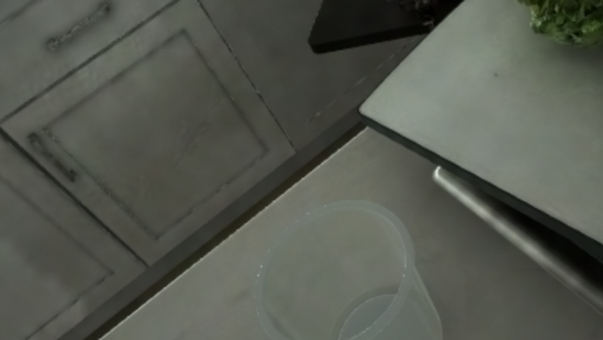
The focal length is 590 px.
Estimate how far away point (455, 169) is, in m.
0.27
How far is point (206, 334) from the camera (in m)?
0.33
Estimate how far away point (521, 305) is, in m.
0.27
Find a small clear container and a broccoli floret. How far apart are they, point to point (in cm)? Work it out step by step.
Small clear container: pixel (368, 293), depth ≈ 30.5 cm
Broccoli floret: pixel (567, 3), depth ≈ 28.6 cm
Gap in the image plane ≈ 17.4 cm
Depth gap = 30.5 - 28.6 = 1.9 cm
Total distance = sqrt(gap in the image plane^2 + depth gap^2) = sqrt(17.4^2 + 1.9^2) = 17.5 cm
